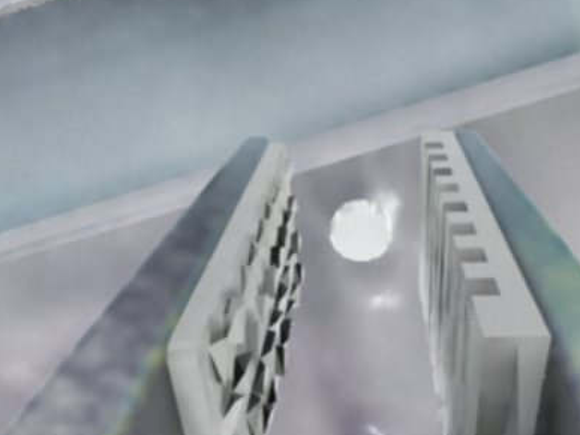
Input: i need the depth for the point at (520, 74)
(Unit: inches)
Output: 3.2in
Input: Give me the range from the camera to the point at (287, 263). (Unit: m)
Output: 0.065m
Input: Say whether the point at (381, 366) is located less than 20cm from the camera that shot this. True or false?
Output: true
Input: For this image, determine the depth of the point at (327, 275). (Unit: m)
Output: 0.090m
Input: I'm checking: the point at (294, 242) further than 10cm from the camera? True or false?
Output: false
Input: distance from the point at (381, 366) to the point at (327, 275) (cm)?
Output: 2.3cm
